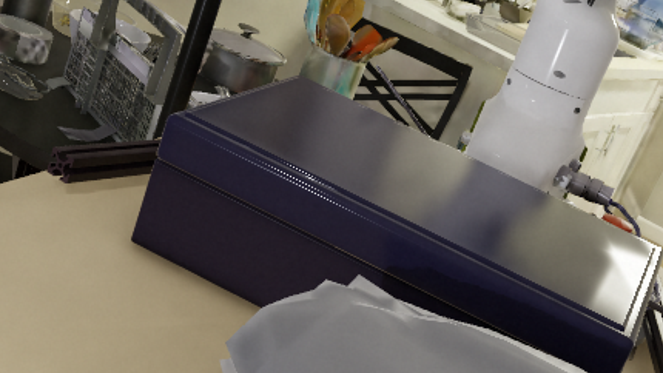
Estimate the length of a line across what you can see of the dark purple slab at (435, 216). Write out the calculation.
Real size ~ 40.9 cm
Edge pixels: (208, 103), (642, 320)
Size in the image = sqrt((642 - 208)**2 + (320 - 103)**2) = 485 px
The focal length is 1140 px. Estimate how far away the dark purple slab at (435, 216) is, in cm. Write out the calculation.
Distance from the camera = focal length * real size / size in the image = 1140 * 40.9 / 485 = 96.1 cm
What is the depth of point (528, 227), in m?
1.012
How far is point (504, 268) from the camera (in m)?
0.900
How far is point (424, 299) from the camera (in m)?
0.919
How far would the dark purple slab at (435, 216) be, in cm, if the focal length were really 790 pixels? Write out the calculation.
Distance from the camera = focal length * real size / size in the image = 790 * 40.9 / 485 = 66.6 cm
